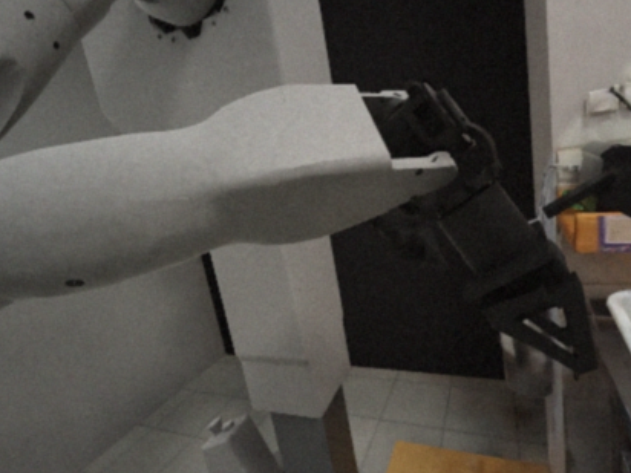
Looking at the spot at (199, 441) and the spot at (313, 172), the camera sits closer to the spot at (313, 172).
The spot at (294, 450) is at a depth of 70 centimeters.
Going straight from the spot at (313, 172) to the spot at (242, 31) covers 38 centimeters.
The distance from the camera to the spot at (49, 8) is 34 centimeters.
